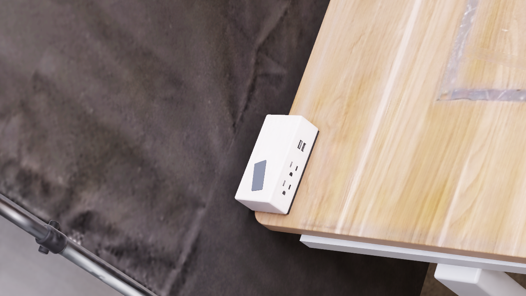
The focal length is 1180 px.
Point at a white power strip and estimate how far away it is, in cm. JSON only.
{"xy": [266, 188], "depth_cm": 166.9}
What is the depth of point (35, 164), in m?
1.515
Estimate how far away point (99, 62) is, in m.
1.567
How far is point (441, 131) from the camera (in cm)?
158.1
